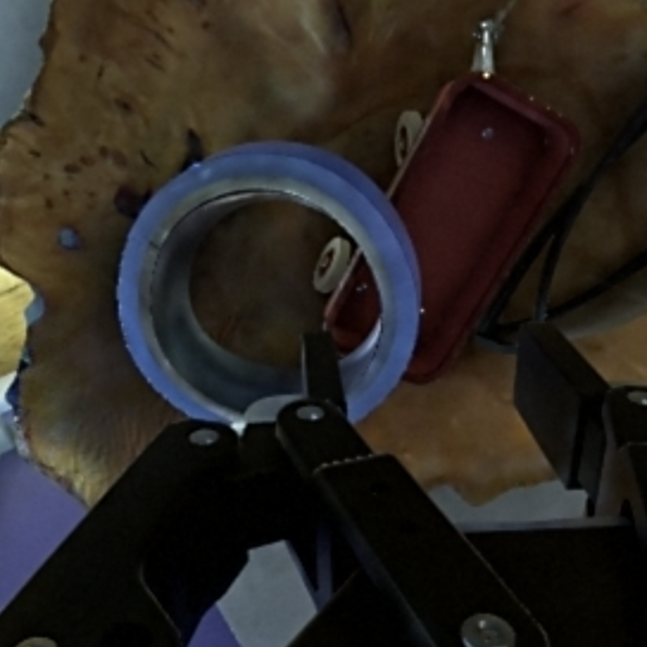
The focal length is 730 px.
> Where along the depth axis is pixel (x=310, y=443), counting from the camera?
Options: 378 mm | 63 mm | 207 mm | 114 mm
114 mm
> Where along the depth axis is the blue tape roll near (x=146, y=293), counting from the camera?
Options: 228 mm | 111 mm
228 mm
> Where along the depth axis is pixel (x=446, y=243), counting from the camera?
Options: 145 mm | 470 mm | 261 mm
261 mm
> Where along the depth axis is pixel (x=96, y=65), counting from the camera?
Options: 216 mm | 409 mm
216 mm
